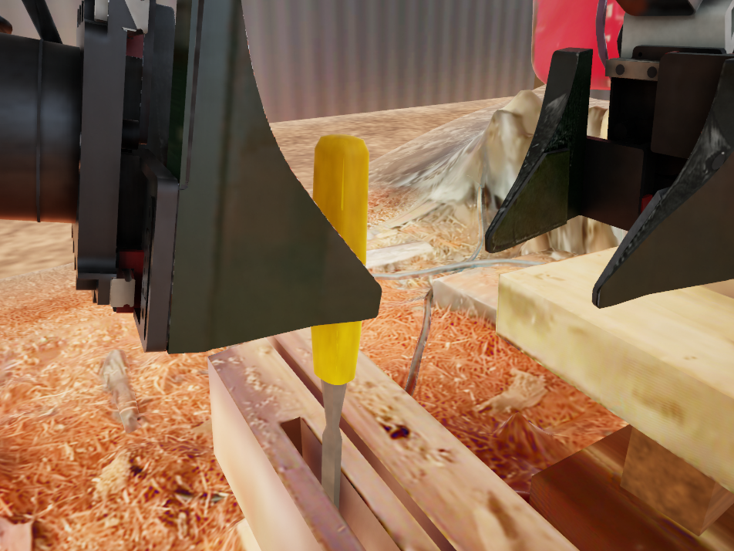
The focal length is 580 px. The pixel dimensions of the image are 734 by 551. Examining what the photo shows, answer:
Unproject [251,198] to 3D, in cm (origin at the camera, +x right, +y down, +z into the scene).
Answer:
(-3.3, -2.2, 16.5)

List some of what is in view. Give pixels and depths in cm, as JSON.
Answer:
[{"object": "grey cable", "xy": [424, 272], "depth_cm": 100.7}, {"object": "thin curved cable", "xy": [415, 368], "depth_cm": 78.4}]

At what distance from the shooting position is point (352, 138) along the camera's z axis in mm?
232

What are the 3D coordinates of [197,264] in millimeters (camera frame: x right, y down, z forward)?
(-46, -3, 159)

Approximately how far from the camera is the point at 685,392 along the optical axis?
1.097 feet

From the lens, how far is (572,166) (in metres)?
0.348

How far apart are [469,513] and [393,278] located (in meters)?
0.773

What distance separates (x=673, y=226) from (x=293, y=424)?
22.6 cm

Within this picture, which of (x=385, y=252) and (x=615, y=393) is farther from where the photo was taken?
(x=385, y=252)

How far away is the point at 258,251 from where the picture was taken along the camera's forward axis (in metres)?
0.173

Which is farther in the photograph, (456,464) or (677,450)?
(677,450)

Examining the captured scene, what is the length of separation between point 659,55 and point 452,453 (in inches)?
9.28

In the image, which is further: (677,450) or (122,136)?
(677,450)

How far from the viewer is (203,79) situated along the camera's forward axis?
146mm

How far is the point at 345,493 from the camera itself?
0.978 ft

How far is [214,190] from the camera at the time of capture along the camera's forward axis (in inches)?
6.10

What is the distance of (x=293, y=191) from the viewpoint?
0.176 m

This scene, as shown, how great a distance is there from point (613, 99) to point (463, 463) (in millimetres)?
223
